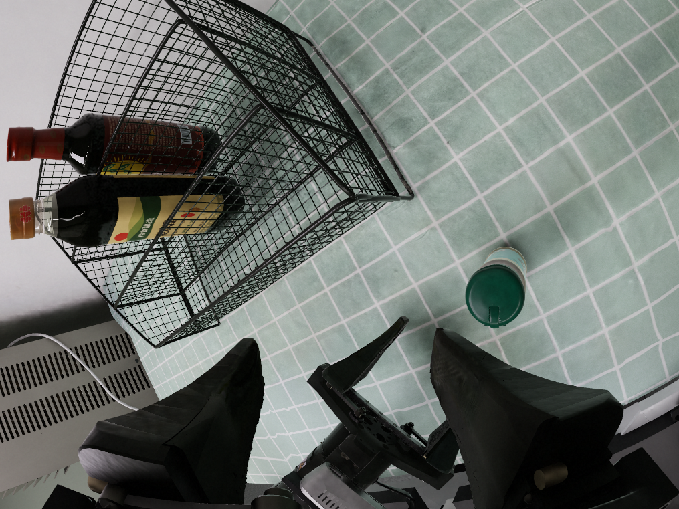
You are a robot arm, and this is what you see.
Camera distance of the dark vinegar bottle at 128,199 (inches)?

9.3 in

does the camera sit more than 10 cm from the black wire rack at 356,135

yes

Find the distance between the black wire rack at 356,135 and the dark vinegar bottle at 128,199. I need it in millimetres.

201 mm

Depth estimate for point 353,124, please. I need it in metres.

0.268 m

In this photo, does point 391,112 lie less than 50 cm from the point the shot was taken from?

yes

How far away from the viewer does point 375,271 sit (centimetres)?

32.6 cm

